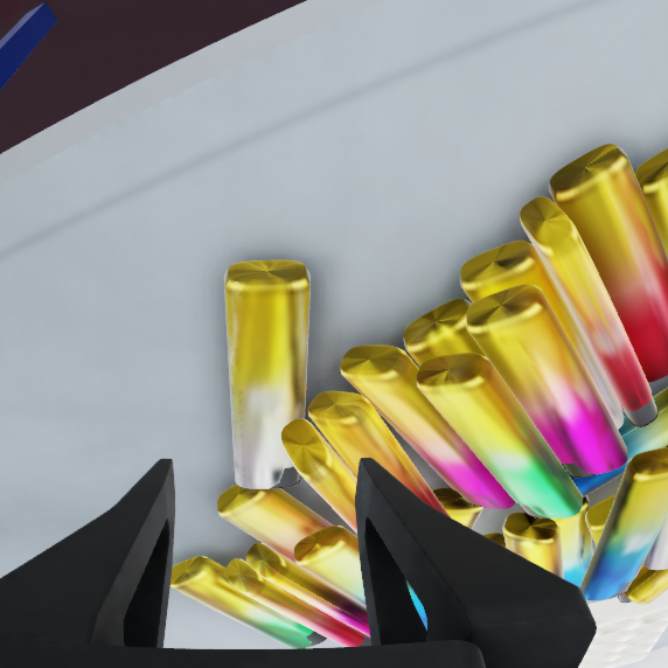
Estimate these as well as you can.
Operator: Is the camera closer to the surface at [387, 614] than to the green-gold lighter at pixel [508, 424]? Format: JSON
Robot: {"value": true}
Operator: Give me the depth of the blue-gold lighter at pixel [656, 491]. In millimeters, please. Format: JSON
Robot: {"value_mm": 210}
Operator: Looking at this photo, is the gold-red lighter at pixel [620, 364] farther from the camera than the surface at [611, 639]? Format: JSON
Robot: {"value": false}
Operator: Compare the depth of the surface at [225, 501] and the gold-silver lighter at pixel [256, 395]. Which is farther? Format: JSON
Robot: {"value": "surface at [225, 501]"}
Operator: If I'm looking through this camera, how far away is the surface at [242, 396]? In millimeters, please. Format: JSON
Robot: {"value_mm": 193}
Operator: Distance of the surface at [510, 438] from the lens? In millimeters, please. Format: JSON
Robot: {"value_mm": 191}
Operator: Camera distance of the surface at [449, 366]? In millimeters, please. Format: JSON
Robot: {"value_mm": 182}
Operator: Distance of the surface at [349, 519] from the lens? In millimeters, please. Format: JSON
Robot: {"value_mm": 206}
